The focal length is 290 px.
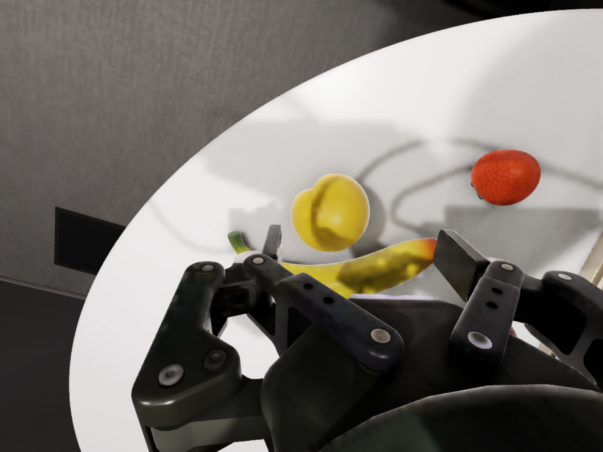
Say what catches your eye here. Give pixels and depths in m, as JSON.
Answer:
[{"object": "red orange small fruit", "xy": [509, 183], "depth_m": 0.201}, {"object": "yellow round fruit", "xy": [335, 212], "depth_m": 0.200}]

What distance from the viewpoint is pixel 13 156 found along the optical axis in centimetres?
97.5

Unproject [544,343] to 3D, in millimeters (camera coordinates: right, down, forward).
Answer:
(94, 46, 112)

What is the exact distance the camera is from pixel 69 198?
102.8 cm

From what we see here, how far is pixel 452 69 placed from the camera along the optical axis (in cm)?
21.4

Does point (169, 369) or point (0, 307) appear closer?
point (169, 369)

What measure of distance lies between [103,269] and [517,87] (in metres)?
0.387

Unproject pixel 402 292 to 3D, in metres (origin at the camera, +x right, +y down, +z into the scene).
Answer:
(0.100, 0.066, 0.287)

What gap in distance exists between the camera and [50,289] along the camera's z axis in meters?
1.154

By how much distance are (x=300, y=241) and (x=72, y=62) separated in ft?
3.441

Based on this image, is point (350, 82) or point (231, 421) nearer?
point (231, 421)

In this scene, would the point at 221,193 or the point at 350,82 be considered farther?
the point at 221,193

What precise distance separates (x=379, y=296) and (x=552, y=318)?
71 mm

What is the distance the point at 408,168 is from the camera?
0.241 meters

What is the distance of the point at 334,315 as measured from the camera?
3.14 inches

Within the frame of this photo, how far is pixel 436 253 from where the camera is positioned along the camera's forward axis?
0.525 feet

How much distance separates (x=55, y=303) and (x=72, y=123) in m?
0.684

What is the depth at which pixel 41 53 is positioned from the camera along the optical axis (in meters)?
0.861
